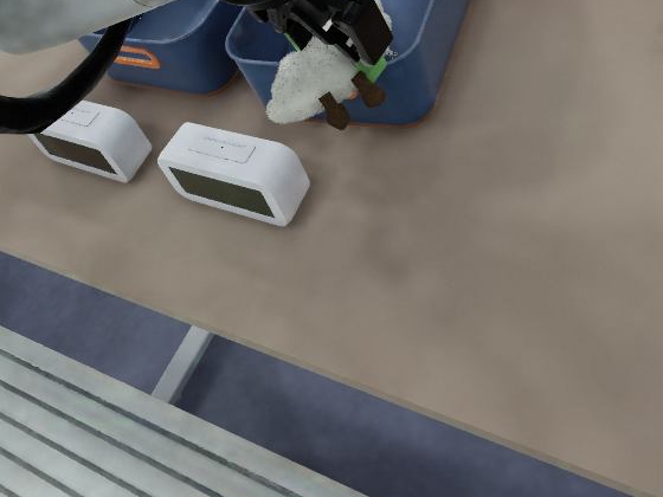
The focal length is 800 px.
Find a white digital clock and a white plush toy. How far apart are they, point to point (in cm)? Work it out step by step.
White digital clock: pixel (264, 172), depth ≈ 68.9 cm
White plush toy: pixel (309, 76), depth ≈ 63.2 cm
Difference across the image ≈ 8.6 cm
Depth difference = 68.9 - 63.2 = 5.7 cm
Total distance = √(difference across the image² + depth difference²) = √(8.6² + 5.7²) = 10.3 cm
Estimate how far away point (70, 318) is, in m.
1.918
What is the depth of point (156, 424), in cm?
81.5
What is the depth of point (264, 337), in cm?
66.5
